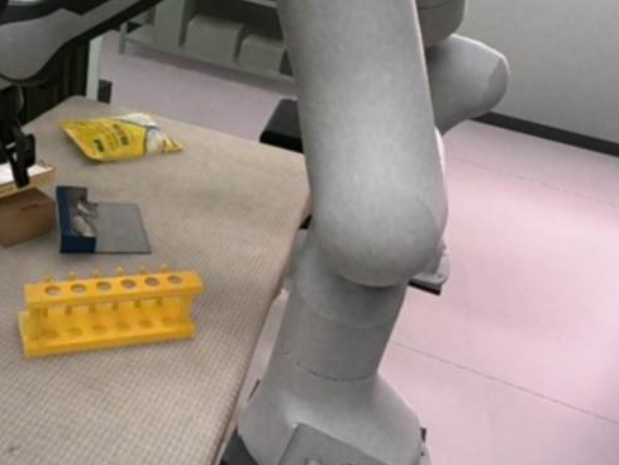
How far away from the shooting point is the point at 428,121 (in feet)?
1.782

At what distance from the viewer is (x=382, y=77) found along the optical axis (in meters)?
0.524

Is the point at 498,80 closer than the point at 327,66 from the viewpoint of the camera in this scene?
No

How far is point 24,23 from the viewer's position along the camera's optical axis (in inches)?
26.76

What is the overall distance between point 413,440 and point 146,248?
1.669 ft

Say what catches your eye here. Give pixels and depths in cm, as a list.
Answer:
- yellow rack (57,322): 81.6 cm
- open container (113,222): 106.9 cm
- marshmallow bag (112,143): 125.8 cm

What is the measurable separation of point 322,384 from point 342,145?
261mm

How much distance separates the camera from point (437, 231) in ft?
1.702

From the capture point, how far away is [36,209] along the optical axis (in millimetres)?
952

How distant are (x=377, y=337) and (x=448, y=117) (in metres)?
0.486

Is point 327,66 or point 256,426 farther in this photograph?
point 256,426

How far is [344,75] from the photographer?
52.3 centimetres

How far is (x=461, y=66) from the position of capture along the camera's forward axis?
0.987 m

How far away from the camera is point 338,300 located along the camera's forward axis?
0.634m

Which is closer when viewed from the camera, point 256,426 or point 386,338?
point 386,338

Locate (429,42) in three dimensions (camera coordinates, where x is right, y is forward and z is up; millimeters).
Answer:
(162, 923, 258)

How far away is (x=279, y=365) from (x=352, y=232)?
9.45 inches

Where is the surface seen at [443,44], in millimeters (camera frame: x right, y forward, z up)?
(195, 1002, 276)
